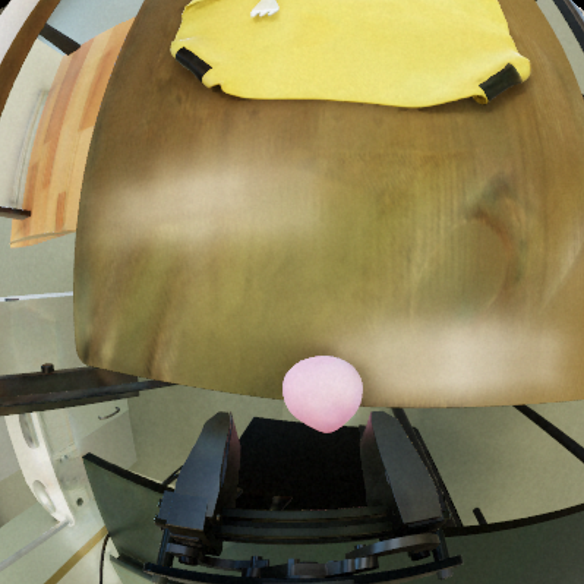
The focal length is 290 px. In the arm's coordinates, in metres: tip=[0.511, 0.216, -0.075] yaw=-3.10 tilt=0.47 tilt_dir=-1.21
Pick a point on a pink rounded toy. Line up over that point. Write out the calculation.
Pink rounded toy: pixel (334, 381)
Going straight down, the gripper lands at: (307, 410)
Error right in the picture ≈ 0.012 m
Error up in the picture ≈ 0.015 m
Picture right, in the arm's axes = (cos(yaw), sin(yaw)) = (cos(-3.10), sin(-3.10)) = (-0.999, -0.042)
Picture up, in the arm's axes = (-sin(yaw), cos(yaw)) = (0.042, -0.999)
Move = error right · picture right + error up · picture up = 0.012 · (-0.999, -0.042) + 0.015 · (0.042, -0.999) = (-0.011, -0.015) m
Goal = tip + move = (0.511, 0.216) + (-0.011, -0.015) = (0.500, 0.201) m
Length of the move = √((-0.011)² + (-0.015)²) = 0.019 m
Lined up before moving (within 0.02 m)? 0.019 < 0.02, so yes
